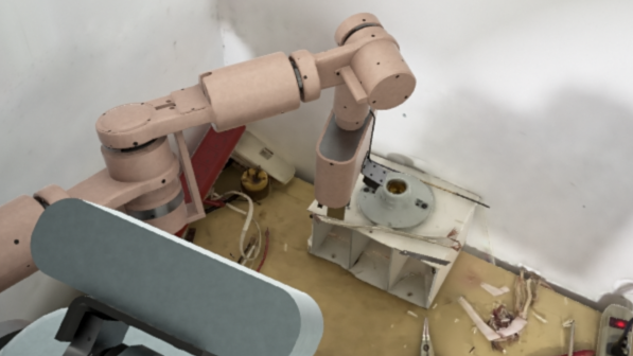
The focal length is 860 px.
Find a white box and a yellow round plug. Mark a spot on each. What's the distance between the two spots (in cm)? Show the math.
White box: pixel (410, 279), depth ≈ 135.3 cm
Yellow round plug: pixel (256, 191), depth ≈ 142.6 cm
Gap in the image plane ≈ 28.9 cm
Depth gap = 142.6 - 135.3 = 7.3 cm
Straight-line distance = sqrt(gap in the image plane^2 + depth gap^2) = sqrt(28.9^2 + 7.3^2) = 29.8 cm
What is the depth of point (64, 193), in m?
0.85
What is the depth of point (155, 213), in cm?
92.5
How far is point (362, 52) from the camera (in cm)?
94.7
